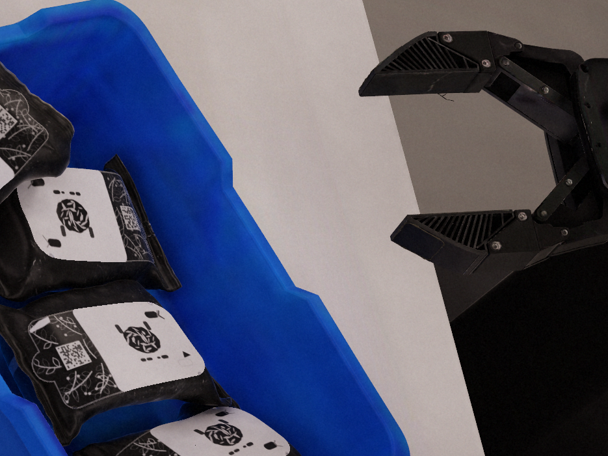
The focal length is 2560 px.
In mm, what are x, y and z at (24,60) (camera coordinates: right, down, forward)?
(-153, -92, 1403)

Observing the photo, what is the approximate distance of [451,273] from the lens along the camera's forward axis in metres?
2.456

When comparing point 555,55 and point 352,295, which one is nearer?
point 555,55

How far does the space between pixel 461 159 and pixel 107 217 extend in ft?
5.571

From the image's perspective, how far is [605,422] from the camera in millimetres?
2115

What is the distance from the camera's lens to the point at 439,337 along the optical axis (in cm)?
159.3

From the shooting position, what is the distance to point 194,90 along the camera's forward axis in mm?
1573

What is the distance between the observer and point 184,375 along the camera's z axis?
1348 millimetres

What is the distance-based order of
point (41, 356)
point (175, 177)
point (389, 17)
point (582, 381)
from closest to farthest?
1. point (41, 356)
2. point (175, 177)
3. point (582, 381)
4. point (389, 17)

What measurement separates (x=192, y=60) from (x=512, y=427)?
650 mm

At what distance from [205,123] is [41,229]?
130mm

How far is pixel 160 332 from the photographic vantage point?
1.365 m

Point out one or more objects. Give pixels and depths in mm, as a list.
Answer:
- black packet [77,362]: 1317 mm

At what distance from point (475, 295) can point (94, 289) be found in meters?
1.126

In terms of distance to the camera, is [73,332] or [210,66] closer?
[73,332]

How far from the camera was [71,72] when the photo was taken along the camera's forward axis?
57.05 inches

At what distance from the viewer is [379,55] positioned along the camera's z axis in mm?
3073

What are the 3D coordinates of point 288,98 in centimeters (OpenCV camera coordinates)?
(-1.0, -8.2, 162.8)
